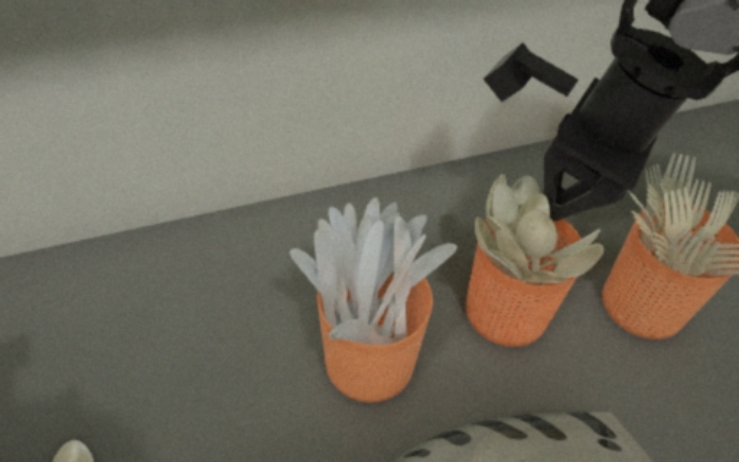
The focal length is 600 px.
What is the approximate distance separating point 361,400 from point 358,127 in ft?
0.963

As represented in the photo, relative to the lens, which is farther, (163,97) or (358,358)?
(163,97)

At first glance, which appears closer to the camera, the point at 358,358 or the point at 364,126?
the point at 358,358

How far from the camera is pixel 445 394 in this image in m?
0.541

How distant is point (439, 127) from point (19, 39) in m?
0.426

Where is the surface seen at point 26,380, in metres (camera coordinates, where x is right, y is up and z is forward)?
(-0.307, -0.134, 0.534)

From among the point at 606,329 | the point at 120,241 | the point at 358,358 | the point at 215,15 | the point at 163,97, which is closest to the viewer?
the point at 358,358

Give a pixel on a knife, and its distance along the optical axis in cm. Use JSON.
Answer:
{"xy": [373, 254], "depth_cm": 48.5}

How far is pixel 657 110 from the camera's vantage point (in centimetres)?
40.8

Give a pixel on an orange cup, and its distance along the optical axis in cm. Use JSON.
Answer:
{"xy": [614, 290], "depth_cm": 58.5}

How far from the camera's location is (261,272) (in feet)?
2.046

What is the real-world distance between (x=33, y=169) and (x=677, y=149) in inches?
29.68

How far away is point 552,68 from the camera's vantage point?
1.509 feet

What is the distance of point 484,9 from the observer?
23.53 inches

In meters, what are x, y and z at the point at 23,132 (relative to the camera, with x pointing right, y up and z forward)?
(-0.307, 0.088, 0.529)

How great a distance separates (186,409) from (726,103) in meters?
0.821

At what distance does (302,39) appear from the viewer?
1.818ft

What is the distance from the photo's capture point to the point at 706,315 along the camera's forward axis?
0.610 metres

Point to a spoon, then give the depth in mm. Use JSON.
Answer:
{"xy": [533, 225], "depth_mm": 485}

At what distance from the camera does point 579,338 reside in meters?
0.586
